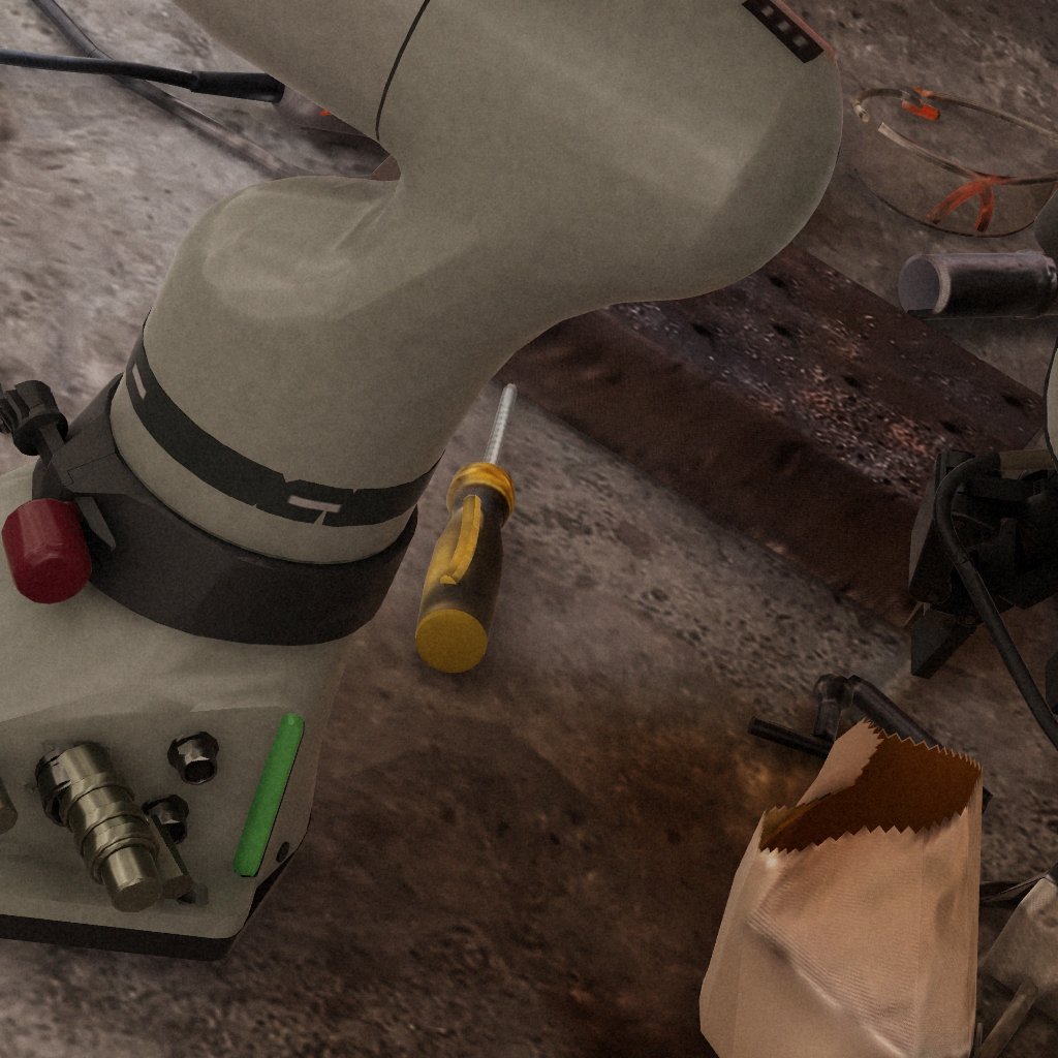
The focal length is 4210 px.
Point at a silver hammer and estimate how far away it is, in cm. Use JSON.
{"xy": [970, 278], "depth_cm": 204.6}
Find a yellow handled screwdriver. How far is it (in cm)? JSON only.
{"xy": [458, 563], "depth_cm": 168.2}
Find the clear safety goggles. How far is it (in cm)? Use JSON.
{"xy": [1010, 201], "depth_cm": 213.8}
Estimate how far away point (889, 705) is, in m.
1.764
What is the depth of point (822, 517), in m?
1.827
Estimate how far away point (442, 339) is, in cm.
135.3
